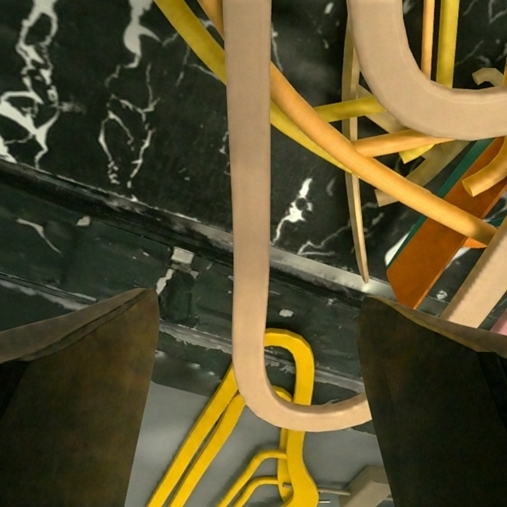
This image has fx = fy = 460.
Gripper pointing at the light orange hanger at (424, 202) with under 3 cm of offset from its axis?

No.

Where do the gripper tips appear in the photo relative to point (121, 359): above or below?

Above.

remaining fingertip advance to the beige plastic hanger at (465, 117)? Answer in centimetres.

4.3 cm.

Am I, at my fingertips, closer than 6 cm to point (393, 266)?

No.

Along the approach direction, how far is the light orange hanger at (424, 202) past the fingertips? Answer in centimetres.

5.0 cm.

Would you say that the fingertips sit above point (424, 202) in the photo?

No.

